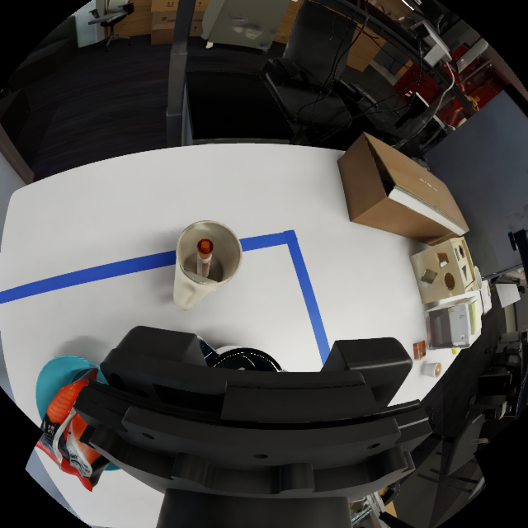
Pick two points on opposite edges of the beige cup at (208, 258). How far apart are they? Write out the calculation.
Physical size ≈ 9.1 cm
Opposite edges: (206, 295), (211, 220)
Size in the image = √((211 − 206)² + (295 − 220)²) = 75 px
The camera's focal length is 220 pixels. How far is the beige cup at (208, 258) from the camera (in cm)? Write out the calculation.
Distance = focal length × physical size ÷ size in the image = 220 × 9.1 ÷ 75 = 26.7 cm
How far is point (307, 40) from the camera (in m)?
0.75
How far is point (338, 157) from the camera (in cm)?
54.2
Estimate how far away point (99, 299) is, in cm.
27.1
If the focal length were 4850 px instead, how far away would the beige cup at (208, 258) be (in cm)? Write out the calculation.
Distance = focal length × physical size ÷ size in the image = 4850 × 9.1 ÷ 75 = 588.5 cm
